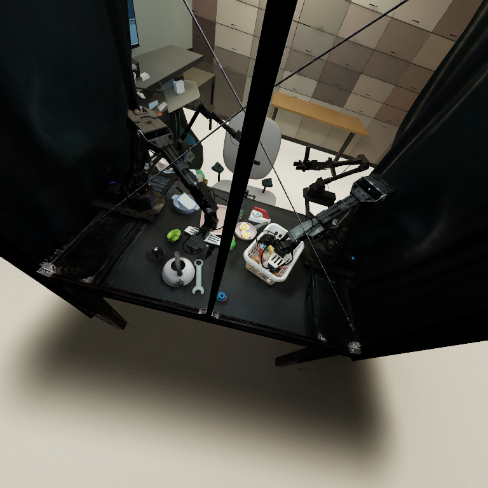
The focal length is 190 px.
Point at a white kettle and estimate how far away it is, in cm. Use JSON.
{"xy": [174, 274], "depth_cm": 69.5}
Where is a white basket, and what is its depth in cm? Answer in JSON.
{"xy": [272, 277], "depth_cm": 72.7}
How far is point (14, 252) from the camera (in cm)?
53.7
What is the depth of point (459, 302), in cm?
47.4
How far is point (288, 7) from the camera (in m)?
0.123
